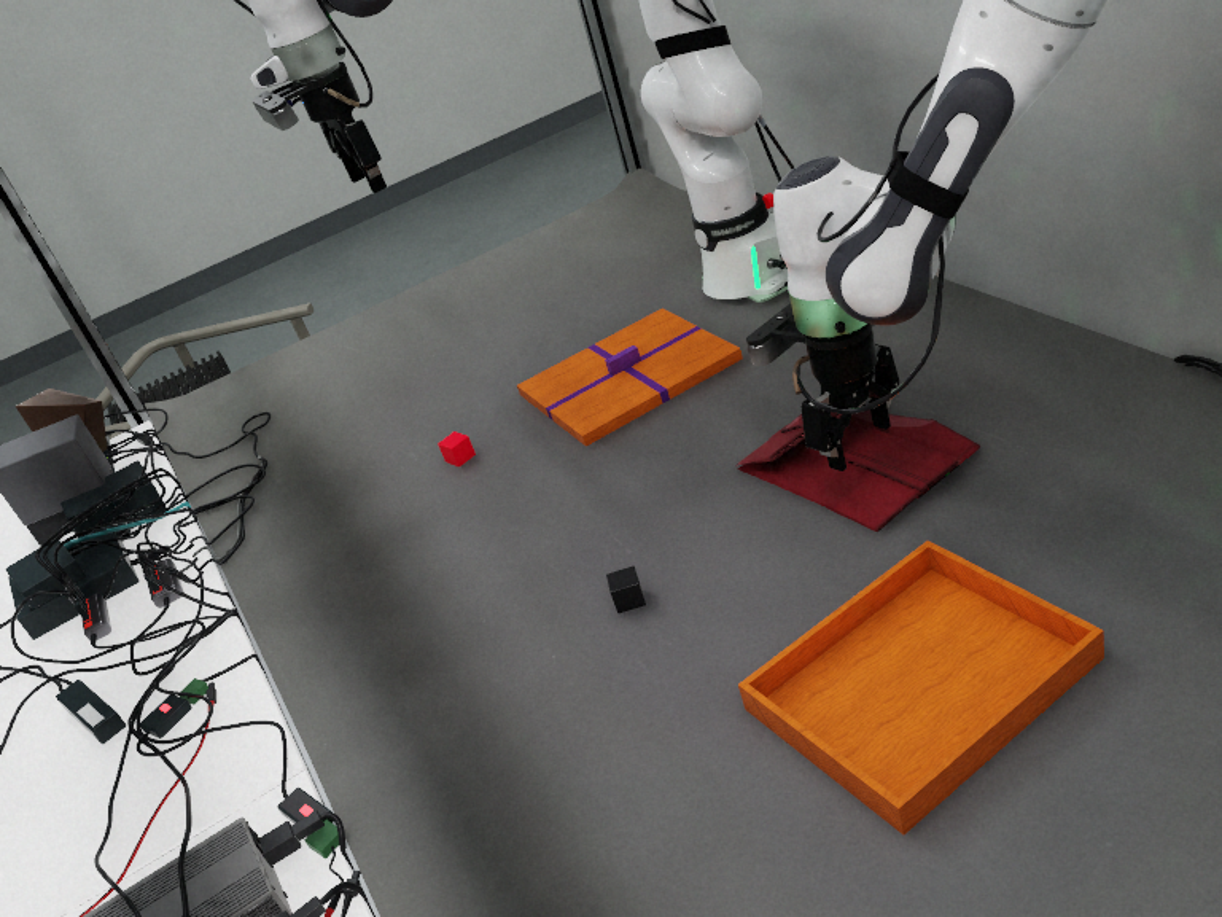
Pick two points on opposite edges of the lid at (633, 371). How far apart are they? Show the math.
Actual size ≈ 30.5 cm
Edges: (549, 416), (707, 332)
Size in the image = √((707 - 549)² + (416 - 332)²) = 179 px
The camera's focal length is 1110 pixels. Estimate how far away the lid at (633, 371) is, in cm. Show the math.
Depth = focal length · actual size / size in the image = 1110 · 30.5 / 179 = 189.1 cm
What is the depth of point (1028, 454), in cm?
140.0
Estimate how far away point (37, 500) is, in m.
1.878
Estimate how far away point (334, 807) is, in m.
1.229
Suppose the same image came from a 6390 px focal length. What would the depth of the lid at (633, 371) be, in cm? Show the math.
Depth = focal length · actual size / size in the image = 6390 · 30.5 / 179 = 1088.8 cm
